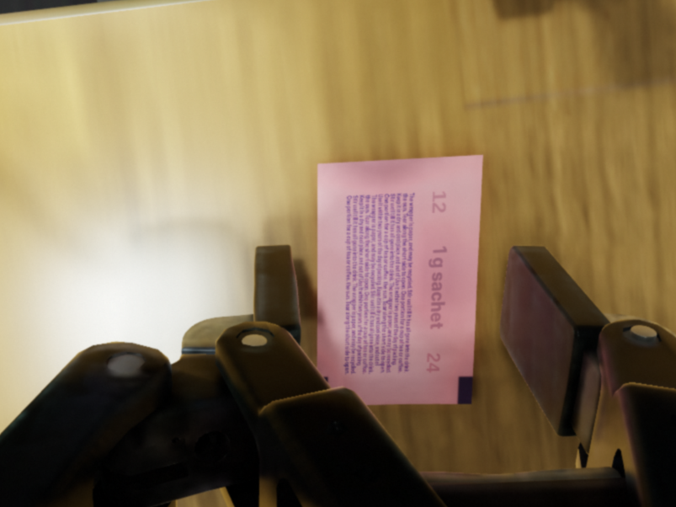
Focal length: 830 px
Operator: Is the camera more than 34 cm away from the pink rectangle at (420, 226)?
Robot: No.
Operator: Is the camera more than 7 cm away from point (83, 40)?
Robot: Yes.
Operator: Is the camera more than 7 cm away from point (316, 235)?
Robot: Yes.
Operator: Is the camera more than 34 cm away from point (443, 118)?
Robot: No.
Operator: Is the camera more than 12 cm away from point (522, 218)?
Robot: Yes.
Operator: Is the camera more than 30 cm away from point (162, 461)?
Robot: No.
